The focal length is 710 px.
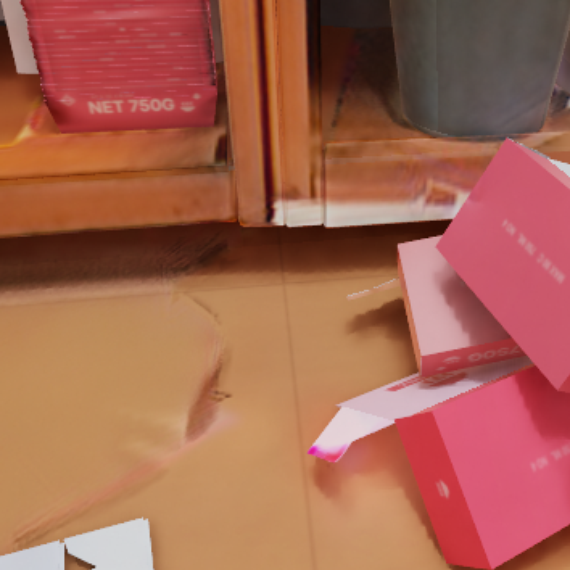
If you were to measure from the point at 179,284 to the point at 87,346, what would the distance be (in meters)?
0.132

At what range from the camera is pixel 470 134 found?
800mm

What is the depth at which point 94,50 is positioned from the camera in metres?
0.771

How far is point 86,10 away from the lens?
745mm

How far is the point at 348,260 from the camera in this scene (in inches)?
35.06

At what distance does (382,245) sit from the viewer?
914 millimetres

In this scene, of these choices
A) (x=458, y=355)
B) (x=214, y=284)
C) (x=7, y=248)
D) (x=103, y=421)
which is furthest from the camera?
(x=7, y=248)

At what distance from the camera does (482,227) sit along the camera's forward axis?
0.555 metres

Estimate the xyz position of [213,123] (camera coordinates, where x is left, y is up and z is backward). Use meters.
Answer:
(0.083, 0.192, -0.837)

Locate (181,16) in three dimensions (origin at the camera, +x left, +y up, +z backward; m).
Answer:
(0.110, 0.288, -0.753)

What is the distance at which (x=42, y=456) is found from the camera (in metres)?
0.667

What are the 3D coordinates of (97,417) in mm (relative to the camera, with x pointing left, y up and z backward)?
(168, -118, -700)

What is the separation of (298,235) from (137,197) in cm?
24.2

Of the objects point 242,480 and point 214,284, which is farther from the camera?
point 214,284

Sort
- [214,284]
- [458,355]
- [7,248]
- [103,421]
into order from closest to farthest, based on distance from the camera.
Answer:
[458,355] < [103,421] < [214,284] < [7,248]

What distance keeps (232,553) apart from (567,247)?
0.339 meters

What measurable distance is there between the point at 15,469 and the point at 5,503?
0.034 meters

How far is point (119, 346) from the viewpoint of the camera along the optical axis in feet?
2.559

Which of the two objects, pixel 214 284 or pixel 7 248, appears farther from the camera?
pixel 7 248

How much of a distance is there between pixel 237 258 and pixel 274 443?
1.000 ft

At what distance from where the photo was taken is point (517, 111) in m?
0.779

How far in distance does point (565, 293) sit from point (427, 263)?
17.3 cm

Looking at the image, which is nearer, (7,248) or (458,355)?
(458,355)
